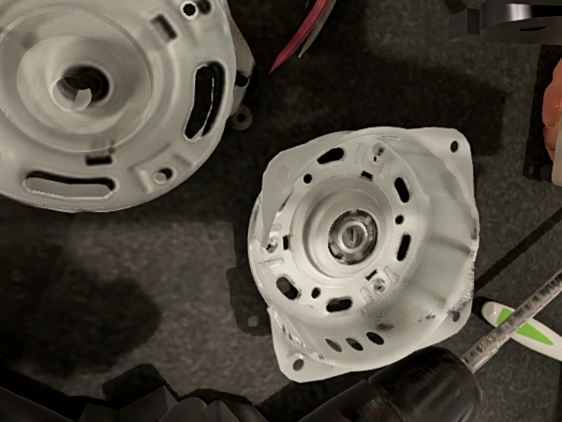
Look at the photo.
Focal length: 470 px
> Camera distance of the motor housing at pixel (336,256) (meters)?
0.174 m
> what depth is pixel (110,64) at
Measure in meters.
0.104 m
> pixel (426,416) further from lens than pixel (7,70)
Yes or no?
yes
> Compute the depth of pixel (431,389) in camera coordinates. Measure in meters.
0.173 m
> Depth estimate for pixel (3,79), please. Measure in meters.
0.102 m
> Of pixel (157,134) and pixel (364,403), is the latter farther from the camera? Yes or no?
yes
